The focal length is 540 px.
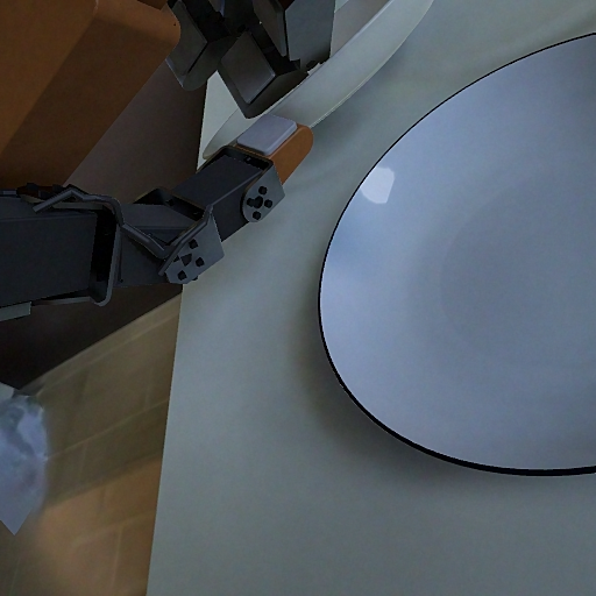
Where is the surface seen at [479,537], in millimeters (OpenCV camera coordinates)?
(60, 79, 176)

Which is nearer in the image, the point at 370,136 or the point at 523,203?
the point at 523,203

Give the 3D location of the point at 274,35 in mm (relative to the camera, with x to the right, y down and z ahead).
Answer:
(-10, -114, 232)

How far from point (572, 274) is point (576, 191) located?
0.039m

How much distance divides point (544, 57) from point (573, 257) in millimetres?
91

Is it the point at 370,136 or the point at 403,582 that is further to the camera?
the point at 370,136

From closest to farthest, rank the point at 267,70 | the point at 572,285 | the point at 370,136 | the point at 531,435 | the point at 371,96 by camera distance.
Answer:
the point at 531,435 → the point at 572,285 → the point at 267,70 → the point at 370,136 → the point at 371,96

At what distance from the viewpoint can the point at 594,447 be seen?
0.147m

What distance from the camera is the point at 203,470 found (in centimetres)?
27.0

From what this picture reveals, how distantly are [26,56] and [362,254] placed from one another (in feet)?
0.496

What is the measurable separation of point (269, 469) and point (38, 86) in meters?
0.177

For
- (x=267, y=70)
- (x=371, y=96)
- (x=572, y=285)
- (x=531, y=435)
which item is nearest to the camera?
(x=531, y=435)

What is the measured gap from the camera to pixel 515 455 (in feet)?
0.511

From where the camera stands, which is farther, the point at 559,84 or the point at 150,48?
the point at 559,84

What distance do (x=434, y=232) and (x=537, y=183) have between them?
47 millimetres

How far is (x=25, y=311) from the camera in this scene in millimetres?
188

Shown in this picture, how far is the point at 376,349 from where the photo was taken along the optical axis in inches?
8.60

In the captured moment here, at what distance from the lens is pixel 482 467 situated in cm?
15.3

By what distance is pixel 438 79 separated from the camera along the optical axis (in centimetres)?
31.7

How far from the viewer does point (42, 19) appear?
156mm

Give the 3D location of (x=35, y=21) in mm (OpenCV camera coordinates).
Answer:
(-77, -81, 157)

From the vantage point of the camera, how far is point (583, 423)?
0.160 metres

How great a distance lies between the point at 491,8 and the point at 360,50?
0.121 m
